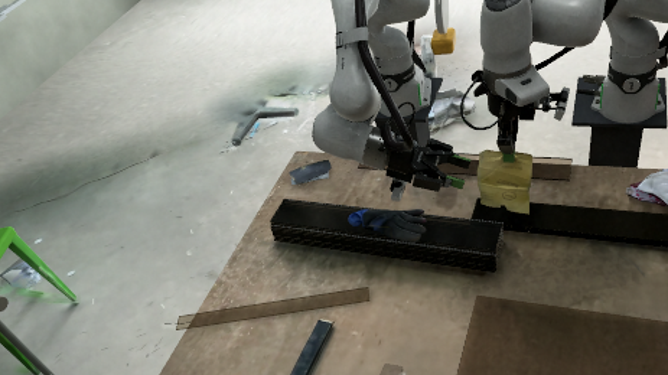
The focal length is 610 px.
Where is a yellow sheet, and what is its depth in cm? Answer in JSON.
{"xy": [505, 178], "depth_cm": 128.4}
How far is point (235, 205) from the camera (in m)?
3.028
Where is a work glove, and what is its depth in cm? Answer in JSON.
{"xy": [388, 222], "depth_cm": 145.7}
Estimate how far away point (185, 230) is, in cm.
296.6
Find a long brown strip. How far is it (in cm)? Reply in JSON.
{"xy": [290, 303], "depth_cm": 143.5}
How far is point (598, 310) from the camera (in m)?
1.263
